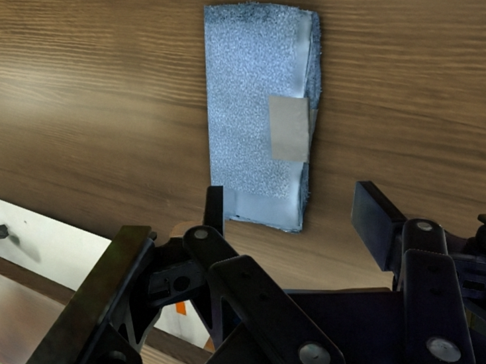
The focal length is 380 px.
1. How broad is the blue towel, in inches? Answer in JSON.
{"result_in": 3.4}
2. Figure out the length of the blue towel. [inches] Answer in JSON.
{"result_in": 6.5}
3. Camera distance of the blue towel, in inches? Answer in JSON.
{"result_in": 10.0}
